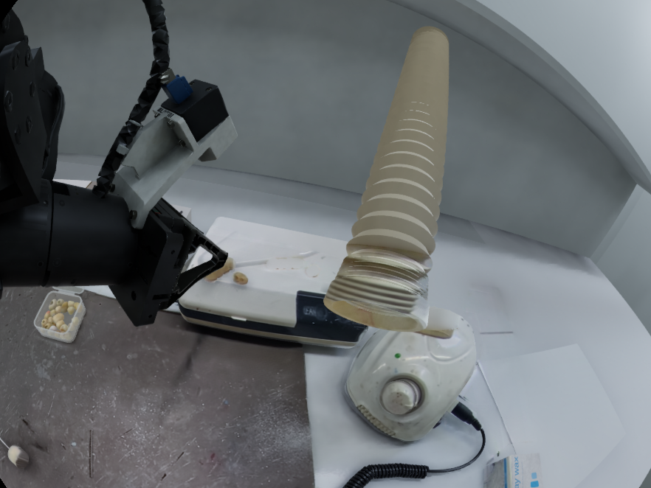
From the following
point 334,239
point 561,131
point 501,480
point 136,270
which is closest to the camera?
point 136,270

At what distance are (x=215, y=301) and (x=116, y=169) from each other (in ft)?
0.566

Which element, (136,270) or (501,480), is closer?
(136,270)

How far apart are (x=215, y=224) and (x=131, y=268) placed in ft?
0.663

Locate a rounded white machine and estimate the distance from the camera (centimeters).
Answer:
(416, 377), 23.1 centimeters

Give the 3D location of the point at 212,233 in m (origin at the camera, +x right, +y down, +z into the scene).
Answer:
(-0.135, -0.013, 0.323)

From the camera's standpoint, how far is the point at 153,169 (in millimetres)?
148

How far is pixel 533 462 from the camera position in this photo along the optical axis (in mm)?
178

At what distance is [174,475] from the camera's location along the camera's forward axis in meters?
0.161

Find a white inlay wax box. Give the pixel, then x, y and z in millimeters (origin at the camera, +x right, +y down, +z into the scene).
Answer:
(523, 485), at (191, 240, 157)

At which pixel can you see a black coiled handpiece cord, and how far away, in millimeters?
(372,470), 197 millimeters

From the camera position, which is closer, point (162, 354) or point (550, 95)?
point (162, 354)

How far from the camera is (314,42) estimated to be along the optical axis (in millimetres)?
467

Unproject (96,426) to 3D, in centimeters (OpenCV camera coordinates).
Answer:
(-21.6, 16.4, 16.3)

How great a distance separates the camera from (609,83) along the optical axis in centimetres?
69.4

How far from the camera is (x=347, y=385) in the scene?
27.0 centimetres

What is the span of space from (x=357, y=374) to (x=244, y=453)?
5.42 inches

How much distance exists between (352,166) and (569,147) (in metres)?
0.701

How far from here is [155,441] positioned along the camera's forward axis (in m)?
0.179

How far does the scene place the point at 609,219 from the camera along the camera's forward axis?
815mm
